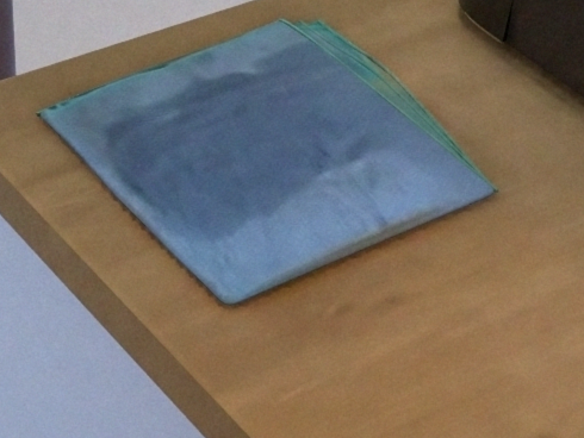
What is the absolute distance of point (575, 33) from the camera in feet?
3.39

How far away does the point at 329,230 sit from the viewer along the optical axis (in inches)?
36.78

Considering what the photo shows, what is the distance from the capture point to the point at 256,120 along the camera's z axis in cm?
100.9

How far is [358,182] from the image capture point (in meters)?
0.97

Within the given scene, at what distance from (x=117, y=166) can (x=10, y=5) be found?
62.2 cm

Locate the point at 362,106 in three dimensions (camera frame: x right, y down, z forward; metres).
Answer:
(0.041, -0.065, 1.027)

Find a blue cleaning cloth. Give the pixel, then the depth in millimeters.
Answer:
(337, 135), 1003 millimeters

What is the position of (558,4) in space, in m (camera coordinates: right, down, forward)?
(0.157, -0.127, 1.037)

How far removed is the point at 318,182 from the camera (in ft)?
3.17

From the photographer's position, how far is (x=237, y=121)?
39.62 inches

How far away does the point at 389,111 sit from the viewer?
1.02m

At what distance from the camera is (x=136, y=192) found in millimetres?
949
